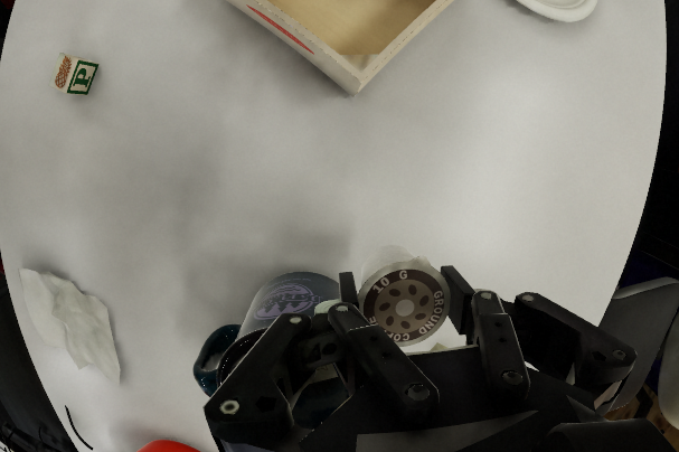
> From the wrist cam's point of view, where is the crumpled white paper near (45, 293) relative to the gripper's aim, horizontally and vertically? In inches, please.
left: 14.1 inches and down: 1.8 inches
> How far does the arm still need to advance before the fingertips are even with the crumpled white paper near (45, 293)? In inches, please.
2.6 inches
